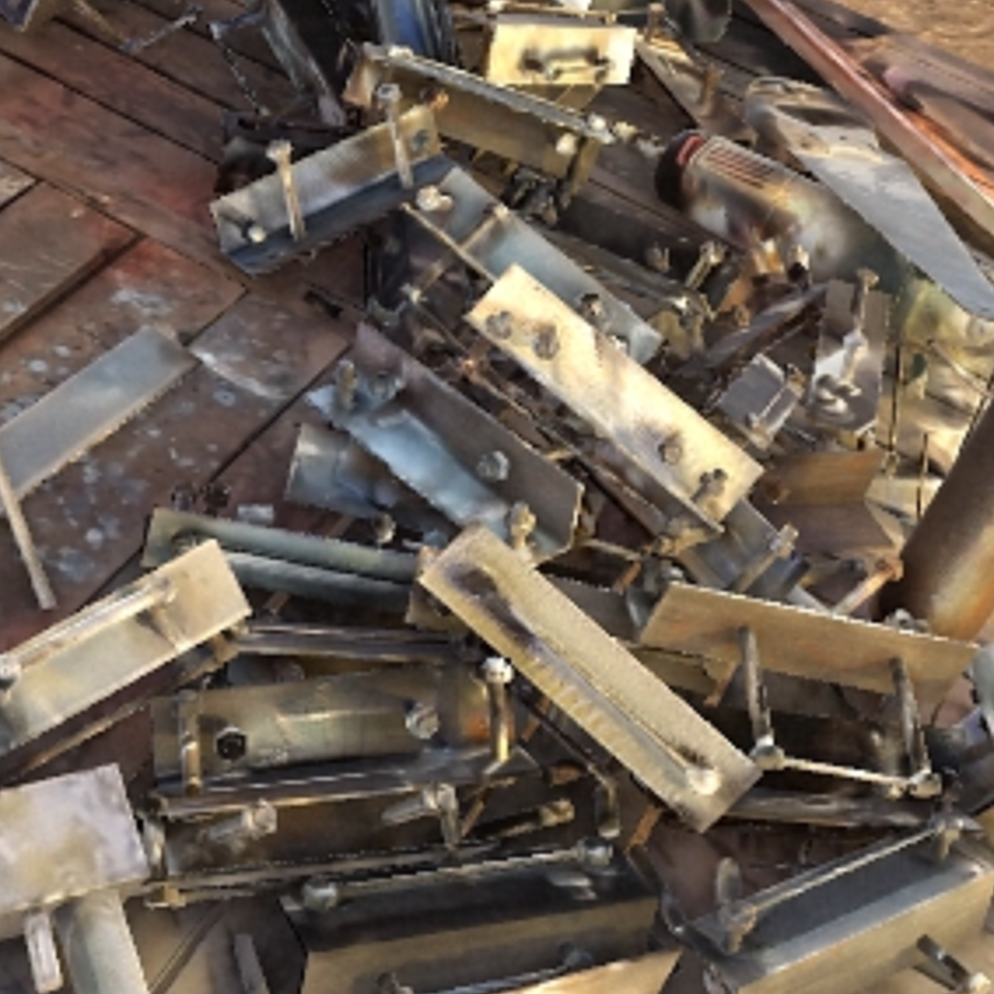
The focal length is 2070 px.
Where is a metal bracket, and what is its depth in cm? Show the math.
Position in the image: (680, 736)
Opposite edges: (430, 553), (721, 811)
Span in the image = sqrt((721 - 430)^2 + (811 - 553)^2) = 389 px
True span ≈ 17.3 cm
Depth = focal length * true span / span in the image = 2070 * 17.3 / 389 = 92.1 cm
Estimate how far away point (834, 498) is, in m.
1.21
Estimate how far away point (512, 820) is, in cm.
95.7
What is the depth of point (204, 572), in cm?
92.3
